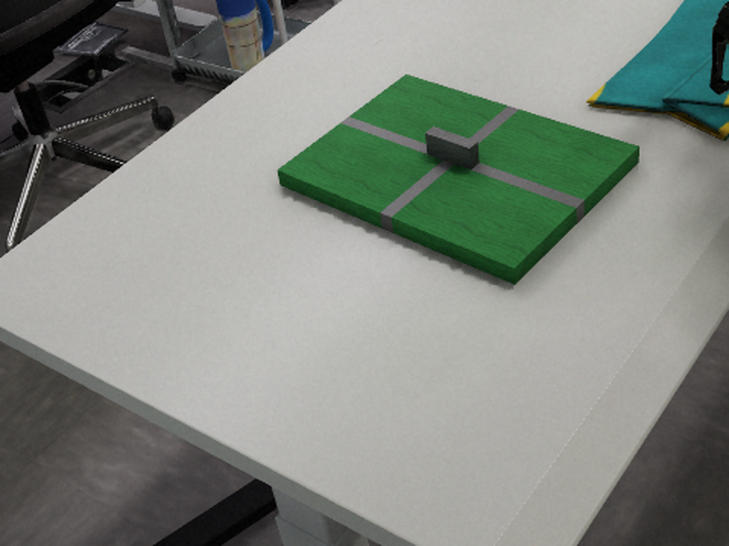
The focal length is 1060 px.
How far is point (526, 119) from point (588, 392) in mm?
372

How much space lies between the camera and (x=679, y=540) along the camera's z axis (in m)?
1.621

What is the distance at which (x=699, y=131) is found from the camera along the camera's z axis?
1100 mm

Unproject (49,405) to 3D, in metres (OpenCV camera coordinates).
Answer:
(-0.600, 0.253, 2.008)

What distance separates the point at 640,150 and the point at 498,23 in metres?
0.323

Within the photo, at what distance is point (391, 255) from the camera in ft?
3.321

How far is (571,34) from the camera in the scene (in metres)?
1.283

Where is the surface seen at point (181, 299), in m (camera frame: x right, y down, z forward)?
(-0.173, 0.025, 1.003)

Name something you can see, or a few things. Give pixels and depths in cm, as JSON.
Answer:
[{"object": "lid", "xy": [535, 187], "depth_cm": 103.0}]

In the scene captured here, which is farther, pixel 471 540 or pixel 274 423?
pixel 274 423

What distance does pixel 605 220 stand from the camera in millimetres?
1011

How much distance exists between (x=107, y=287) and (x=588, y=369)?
1.530 feet

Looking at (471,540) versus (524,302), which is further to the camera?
(524,302)

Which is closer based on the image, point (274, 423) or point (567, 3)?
point (274, 423)

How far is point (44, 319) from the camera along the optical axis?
1006mm

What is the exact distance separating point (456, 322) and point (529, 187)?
7.04 inches

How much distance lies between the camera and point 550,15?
1323 mm

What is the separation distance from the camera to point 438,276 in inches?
38.61
